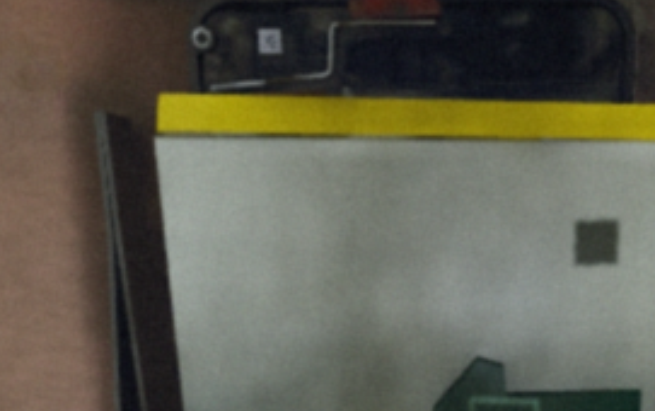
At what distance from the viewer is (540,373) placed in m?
0.06

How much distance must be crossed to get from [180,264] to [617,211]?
6.1 cm

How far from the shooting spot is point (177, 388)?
0.11 meters

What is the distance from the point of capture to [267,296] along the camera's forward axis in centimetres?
6.9

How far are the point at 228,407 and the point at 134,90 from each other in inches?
2.60

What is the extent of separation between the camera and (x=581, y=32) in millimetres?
70

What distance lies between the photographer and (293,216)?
6.8 centimetres

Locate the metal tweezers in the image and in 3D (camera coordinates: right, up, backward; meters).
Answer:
(148, 402), at (-0.031, -0.040, -0.099)

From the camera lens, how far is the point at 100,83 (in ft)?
0.37

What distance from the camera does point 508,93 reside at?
0.247ft

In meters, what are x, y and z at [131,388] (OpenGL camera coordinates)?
(-0.035, -0.038, -0.103)

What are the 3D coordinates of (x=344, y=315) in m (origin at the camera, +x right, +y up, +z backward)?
(0.004, -0.016, -0.066)

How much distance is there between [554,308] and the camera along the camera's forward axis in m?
0.06
